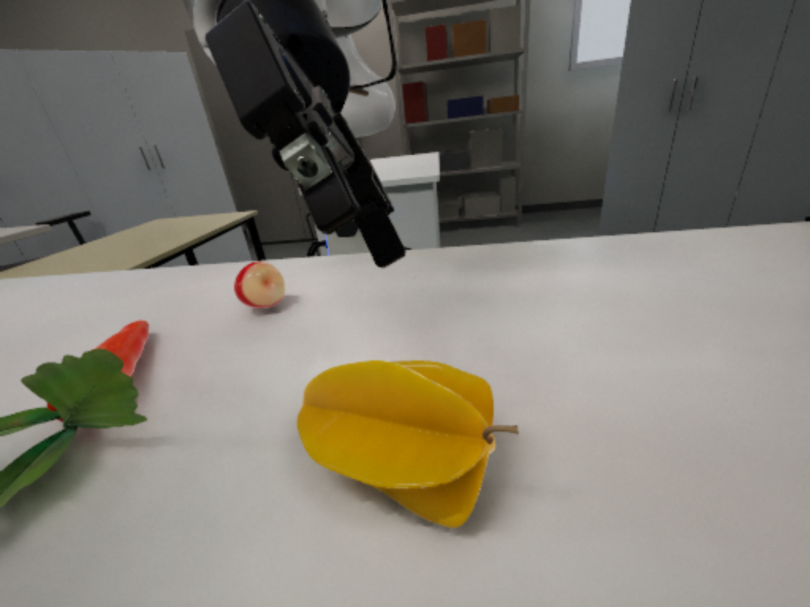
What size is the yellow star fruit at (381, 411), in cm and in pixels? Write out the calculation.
True size ≈ 10.8 cm
Endpoints: (314, 377), (485, 465)
Size in the image = √((485 − 314)² + (465 − 377)²) = 192 px
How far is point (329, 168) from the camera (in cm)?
16.6
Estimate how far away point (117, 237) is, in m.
1.24
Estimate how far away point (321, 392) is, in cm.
21.5
